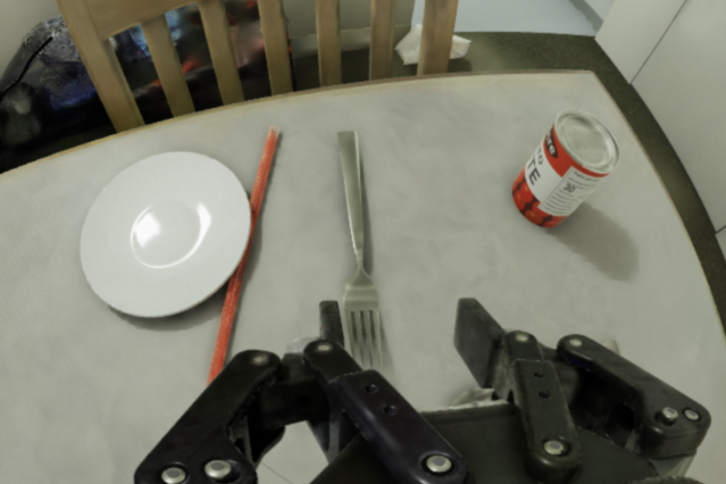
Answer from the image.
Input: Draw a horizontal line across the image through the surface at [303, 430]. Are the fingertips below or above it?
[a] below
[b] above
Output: b
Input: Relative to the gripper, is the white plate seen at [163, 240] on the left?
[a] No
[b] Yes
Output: b
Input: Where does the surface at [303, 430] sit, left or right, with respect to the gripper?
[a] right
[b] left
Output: b
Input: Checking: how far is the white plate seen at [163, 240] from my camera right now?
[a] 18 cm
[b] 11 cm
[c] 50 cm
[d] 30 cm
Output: d
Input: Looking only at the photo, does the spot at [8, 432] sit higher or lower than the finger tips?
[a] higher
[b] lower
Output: b
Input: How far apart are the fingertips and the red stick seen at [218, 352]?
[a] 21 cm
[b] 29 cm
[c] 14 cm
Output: c
